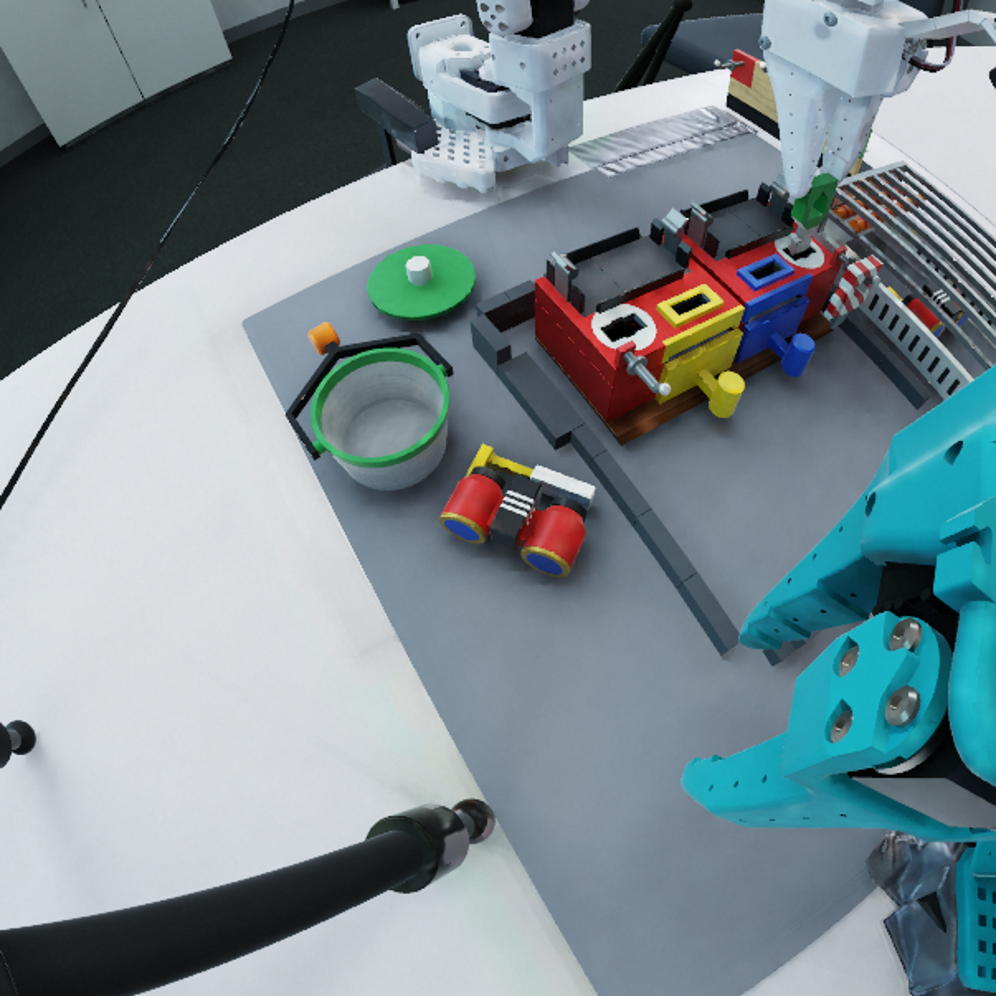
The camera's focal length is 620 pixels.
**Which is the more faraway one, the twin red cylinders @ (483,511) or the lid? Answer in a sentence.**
The lid is the farther one.

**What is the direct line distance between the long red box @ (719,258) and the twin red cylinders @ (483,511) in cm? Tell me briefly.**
Estimated: 16.5 centimeters.

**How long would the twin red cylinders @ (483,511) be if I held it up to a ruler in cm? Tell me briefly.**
Maybe 5.3 centimeters.

